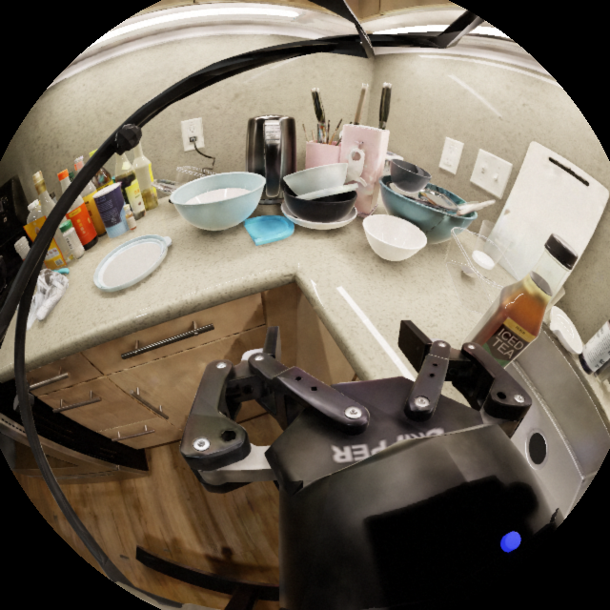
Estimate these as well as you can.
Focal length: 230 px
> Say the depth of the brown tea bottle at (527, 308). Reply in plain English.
The camera sees the brown tea bottle at (527, 308) at a depth of 166 mm.
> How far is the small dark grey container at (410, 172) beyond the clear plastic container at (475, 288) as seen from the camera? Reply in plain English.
The extra depth of the small dark grey container at (410, 172) over the clear plastic container at (475, 288) is 114 mm.
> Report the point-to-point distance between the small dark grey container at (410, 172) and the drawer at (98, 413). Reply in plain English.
The small dark grey container at (410, 172) and the drawer at (98, 413) sit about 1057 mm from each other.
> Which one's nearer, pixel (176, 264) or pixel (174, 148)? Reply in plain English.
In the depth comparison of pixel (176, 264) and pixel (174, 148), the closer one is pixel (176, 264).
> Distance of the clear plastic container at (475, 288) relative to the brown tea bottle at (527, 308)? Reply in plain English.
Between the brown tea bottle at (527, 308) and the clear plastic container at (475, 288), the distance is 151 mm.
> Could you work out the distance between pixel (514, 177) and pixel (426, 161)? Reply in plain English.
The real-world distance between pixel (514, 177) and pixel (426, 161) is approximately 331 mm.
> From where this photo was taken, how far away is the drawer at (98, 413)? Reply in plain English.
The camera depth at the drawer at (98, 413) is 448 mm.
